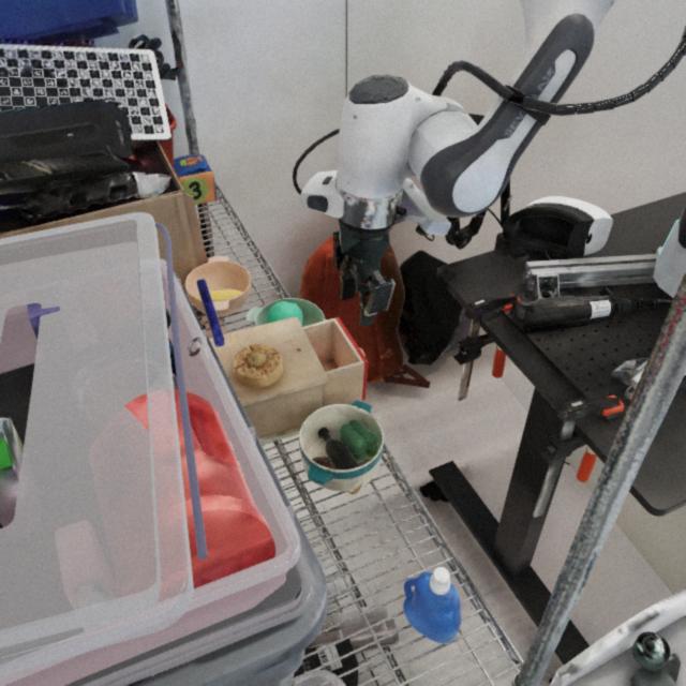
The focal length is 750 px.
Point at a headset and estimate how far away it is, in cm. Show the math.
Pixel: (584, 221)
Edges: (514, 213), (605, 243)
Span in the image = √((605 − 514)² + (243 − 213)²) = 96 px
Physical span ≈ 18.1 cm
Depth = focal length × physical span ÷ span in the image = 750 × 18.1 ÷ 96 = 141.4 cm
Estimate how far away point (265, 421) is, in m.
1.132
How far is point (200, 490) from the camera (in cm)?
63.5
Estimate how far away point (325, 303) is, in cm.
201.2
